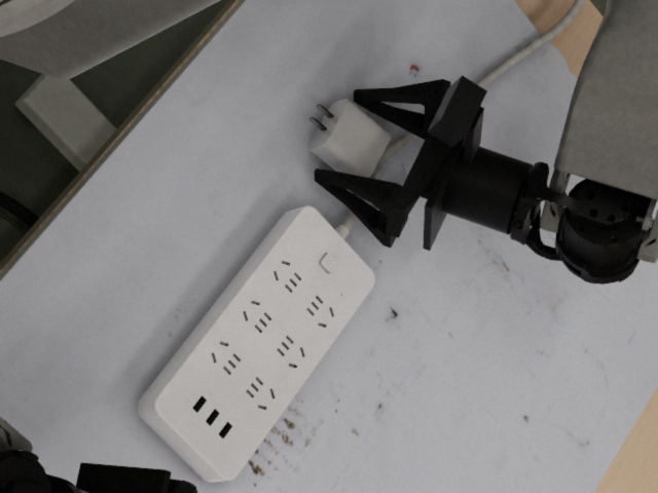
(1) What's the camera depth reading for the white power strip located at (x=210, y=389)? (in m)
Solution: 1.28
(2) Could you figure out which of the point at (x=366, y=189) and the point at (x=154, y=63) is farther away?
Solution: point at (x=154, y=63)
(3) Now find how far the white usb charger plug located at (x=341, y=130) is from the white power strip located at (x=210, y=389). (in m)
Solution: 0.24
